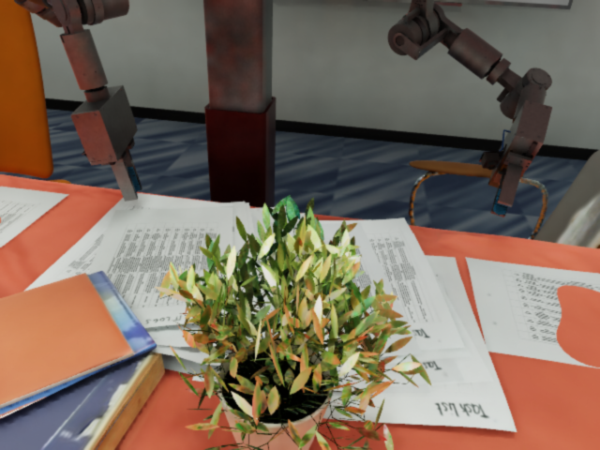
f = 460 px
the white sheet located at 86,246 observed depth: 0.764 metres
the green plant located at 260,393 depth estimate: 0.318 metres
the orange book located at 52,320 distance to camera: 0.556 metres
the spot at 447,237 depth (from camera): 0.846 metres
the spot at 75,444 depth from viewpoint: 0.433 metres
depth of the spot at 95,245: 0.768 metres
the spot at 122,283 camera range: 0.680 metres
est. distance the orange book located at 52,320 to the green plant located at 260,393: 0.360 metres
